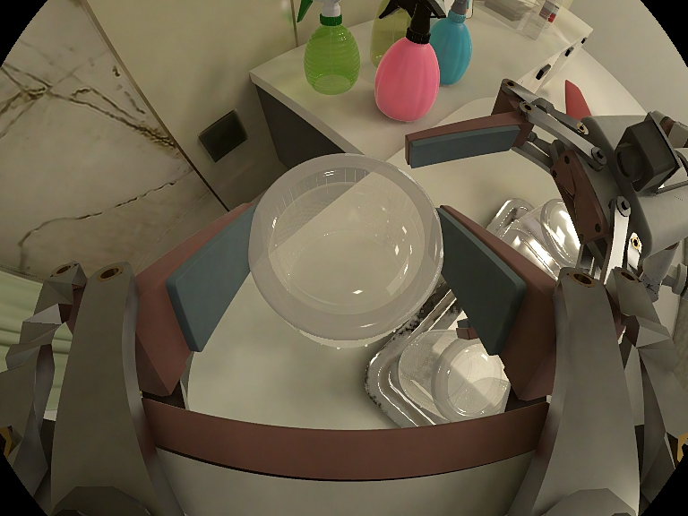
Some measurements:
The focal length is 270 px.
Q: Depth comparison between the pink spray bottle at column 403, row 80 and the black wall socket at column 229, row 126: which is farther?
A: black wall socket
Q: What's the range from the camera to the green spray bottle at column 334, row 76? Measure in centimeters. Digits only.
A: 33.1
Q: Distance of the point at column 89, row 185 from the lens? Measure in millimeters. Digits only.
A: 309
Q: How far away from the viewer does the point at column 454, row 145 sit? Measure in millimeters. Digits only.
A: 114
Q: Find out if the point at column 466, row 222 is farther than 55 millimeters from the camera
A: Yep.
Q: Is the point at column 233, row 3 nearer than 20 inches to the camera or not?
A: Yep.
